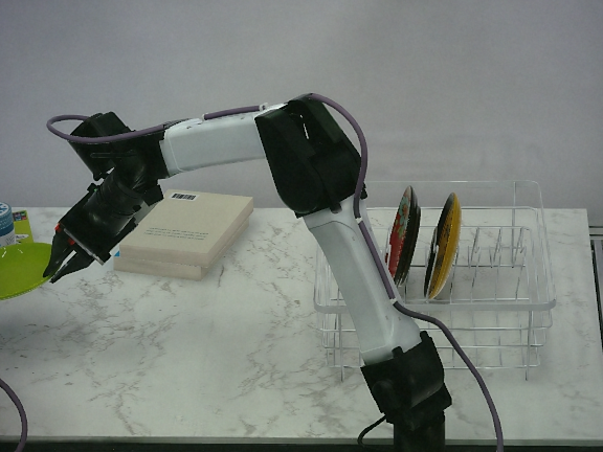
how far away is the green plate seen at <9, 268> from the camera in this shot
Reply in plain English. The green plate seen at <9, 268> lies at roughly 3.61 metres from the camera.
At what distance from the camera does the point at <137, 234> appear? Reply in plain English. From the viewpoint of this photo, the point at <137, 234> is 3.85 metres away.
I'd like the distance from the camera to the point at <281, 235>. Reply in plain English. The distance between the lens and the point at <281, 235> is 3.94 metres.
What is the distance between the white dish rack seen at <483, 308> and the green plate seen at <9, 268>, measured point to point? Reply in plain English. The real-world distance between the white dish rack seen at <483, 308> and the green plate seen at <9, 268> is approximately 0.63 metres.
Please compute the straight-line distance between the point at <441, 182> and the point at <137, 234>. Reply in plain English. The direct distance between the point at <441, 182> and the point at <137, 234> works out to 0.43 metres.
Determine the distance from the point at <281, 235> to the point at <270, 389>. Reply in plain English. Taking depth into account, the point at <281, 235> and the point at <270, 389> are 0.48 metres apart.
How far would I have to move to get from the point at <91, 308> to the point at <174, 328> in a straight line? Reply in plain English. From the point at <91, 308> to the point at <174, 328> it is 0.13 metres.
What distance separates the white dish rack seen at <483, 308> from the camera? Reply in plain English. Measured from the camera, the white dish rack seen at <483, 308> is 3.45 metres away.
